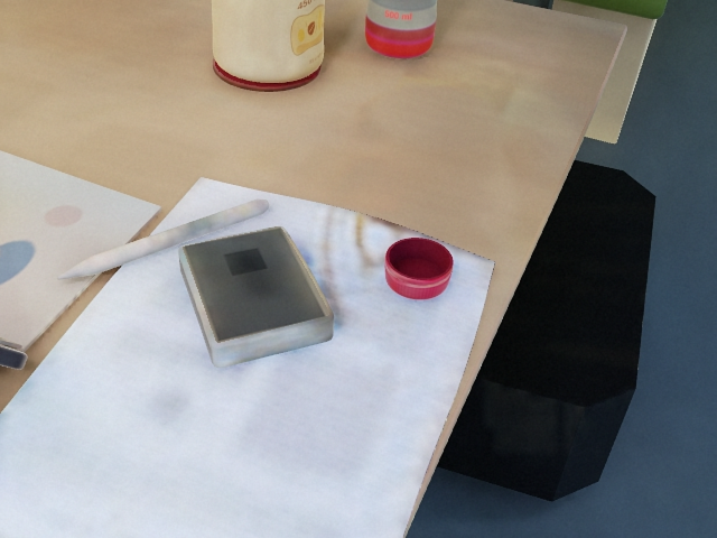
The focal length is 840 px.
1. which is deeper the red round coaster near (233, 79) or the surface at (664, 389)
Farther: the surface at (664, 389)
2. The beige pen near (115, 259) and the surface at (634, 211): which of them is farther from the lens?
That's the surface at (634, 211).
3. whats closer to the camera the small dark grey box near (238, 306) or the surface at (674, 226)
Should be the small dark grey box near (238, 306).
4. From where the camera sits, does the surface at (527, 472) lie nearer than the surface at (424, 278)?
no
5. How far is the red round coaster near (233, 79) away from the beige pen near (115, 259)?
My estimate is 25.3cm.
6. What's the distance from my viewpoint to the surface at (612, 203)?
146.0cm from the camera.
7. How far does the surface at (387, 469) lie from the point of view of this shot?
It's 41.7cm away.
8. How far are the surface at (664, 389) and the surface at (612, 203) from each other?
33.9cm
